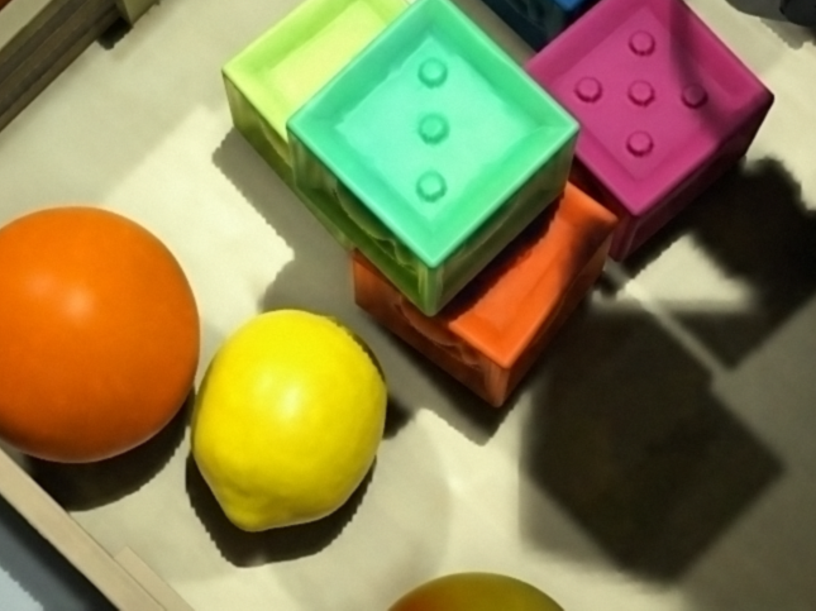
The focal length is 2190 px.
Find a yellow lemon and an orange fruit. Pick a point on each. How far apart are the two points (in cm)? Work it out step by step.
Yellow lemon: at (299, 421), depth ≈ 58.6 cm
Orange fruit: at (61, 314), depth ≈ 57.5 cm
Difference in the image plane ≈ 6.8 cm
Depth difference = 58.6 − 57.5 = 1.1 cm
Straight-line distance = √(difference in the image plane² + depth difference²) = √(6.8² + 1.1²) = 6.9 cm
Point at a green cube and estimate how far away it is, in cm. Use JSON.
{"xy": [438, 204], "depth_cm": 54.7}
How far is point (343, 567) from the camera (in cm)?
62.7
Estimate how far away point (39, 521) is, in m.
0.582
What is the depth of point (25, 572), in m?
0.631
